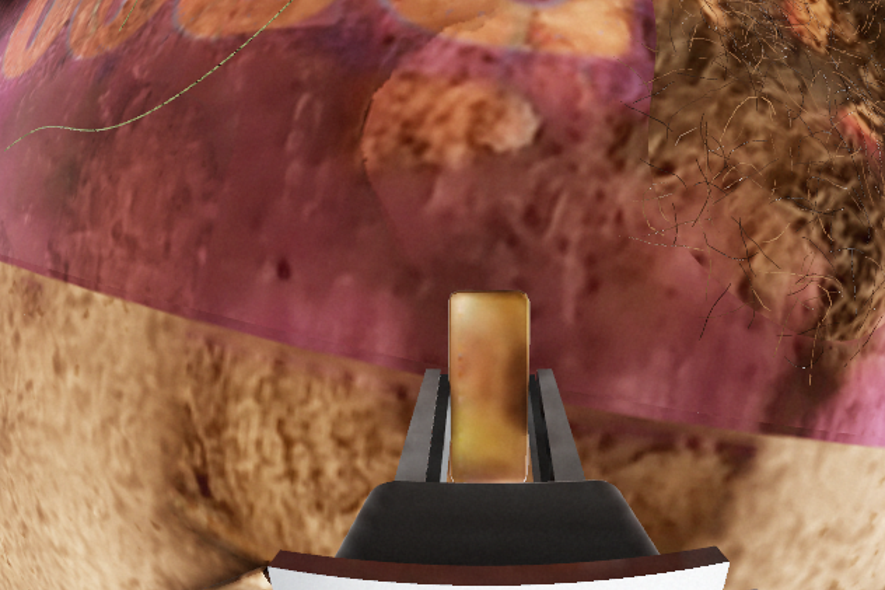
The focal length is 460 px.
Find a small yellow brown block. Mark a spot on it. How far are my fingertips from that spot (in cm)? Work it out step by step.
Where the fingertips would meet: at (489, 390), depth ≈ 12.8 cm
Small yellow brown block: at (492, 351), depth ≈ 11.9 cm
Forward = object depth - fingertip depth = 11.9 - 12.8 = -0.9 cm
Right of the fingertips ≈ 0.1 cm
Down from the fingertips ≈ -1.2 cm
Total distance = √(forward² + right² + down²) = √((-0.9)² + 0.1² + (-1.2)²) = 1.5 cm
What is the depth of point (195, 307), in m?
0.211
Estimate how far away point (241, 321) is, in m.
0.210
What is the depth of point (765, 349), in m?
0.194
